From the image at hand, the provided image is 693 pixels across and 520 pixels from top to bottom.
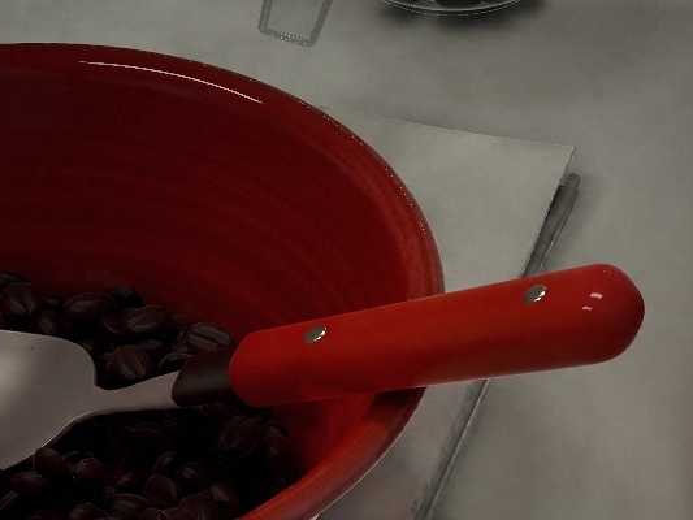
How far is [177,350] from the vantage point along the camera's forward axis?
0.563m

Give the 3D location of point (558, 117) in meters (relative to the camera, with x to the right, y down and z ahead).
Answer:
(0.051, -0.034, 0.669)

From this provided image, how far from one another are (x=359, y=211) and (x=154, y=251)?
5.9 cm

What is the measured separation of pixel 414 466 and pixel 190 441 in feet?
0.158

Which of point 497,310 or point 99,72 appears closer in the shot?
point 497,310

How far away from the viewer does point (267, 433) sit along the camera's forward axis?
21.80 inches

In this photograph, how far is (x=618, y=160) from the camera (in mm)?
655

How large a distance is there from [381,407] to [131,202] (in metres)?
0.112

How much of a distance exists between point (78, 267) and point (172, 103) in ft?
0.140

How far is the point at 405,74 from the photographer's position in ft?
2.245

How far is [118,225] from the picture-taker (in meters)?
0.589

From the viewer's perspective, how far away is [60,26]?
2.305 ft

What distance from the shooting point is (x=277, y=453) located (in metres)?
0.546

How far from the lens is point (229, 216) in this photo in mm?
578

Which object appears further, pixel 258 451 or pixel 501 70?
pixel 501 70

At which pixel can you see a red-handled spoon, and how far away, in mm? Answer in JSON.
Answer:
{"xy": [561, 330], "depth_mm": 460}

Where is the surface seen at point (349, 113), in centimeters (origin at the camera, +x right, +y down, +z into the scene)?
(0.1, -3.5, 66.2)
